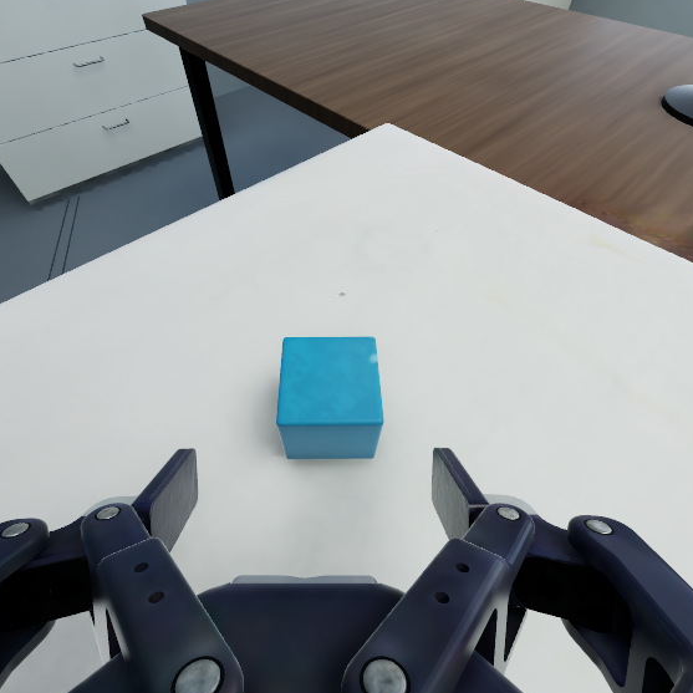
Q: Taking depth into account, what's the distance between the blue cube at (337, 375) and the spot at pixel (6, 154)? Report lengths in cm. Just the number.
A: 186.2
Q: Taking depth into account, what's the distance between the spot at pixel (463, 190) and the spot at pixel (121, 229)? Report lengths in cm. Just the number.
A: 153.2
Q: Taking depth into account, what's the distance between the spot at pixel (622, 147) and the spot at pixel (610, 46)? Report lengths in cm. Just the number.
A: 38.9
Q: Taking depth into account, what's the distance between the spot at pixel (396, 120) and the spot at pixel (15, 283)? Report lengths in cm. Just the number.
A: 146.6
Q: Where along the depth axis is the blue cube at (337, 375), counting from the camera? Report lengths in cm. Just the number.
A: 18.9
